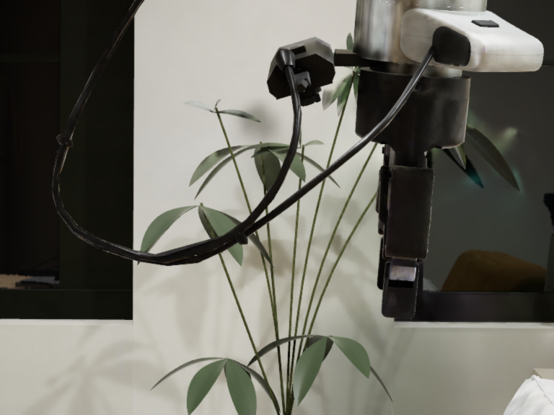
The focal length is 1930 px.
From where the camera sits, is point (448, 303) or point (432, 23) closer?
point (432, 23)

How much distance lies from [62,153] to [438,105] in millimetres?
252

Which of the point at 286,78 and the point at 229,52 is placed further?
the point at 229,52

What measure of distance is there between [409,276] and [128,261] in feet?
6.70

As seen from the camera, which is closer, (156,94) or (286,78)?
(286,78)

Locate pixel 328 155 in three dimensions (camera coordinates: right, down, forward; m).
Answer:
(0.084, -0.086, 3.162)

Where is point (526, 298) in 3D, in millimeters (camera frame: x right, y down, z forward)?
(423, 155, 3274)

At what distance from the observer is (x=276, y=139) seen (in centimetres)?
316.2

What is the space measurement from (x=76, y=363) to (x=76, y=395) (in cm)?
5.2

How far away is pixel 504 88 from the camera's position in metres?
3.30

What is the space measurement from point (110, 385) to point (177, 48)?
56.3 cm

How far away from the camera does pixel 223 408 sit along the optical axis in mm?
3170

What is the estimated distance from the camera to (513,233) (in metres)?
3.30

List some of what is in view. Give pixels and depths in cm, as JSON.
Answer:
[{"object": "potted plant", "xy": [207, 373], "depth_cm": 290.7}]

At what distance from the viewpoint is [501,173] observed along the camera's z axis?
9.923ft

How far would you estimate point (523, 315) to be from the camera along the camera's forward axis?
128.93 inches

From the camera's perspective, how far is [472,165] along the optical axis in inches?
129.92

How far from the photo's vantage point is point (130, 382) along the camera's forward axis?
10.401 feet
